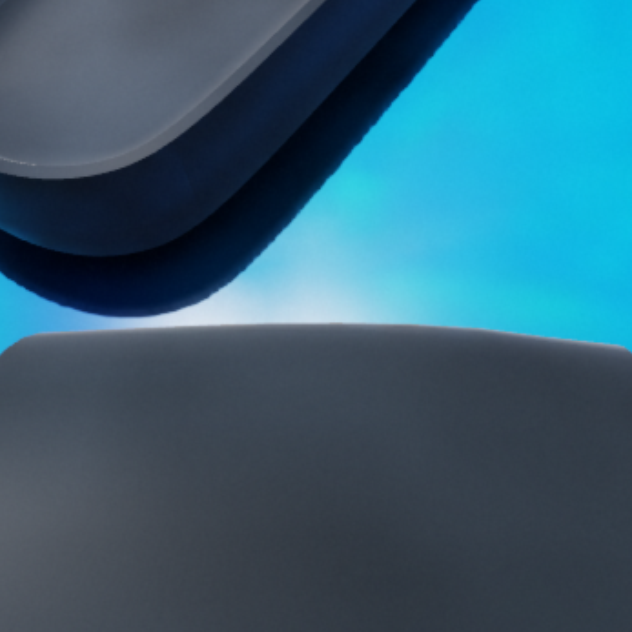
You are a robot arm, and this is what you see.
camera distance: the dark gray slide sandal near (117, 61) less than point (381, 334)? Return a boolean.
false

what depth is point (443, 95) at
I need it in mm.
175 mm

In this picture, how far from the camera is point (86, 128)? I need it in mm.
156 mm

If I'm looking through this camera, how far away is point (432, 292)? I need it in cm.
15.0 cm

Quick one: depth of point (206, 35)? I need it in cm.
16.7 cm

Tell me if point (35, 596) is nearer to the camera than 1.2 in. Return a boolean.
false

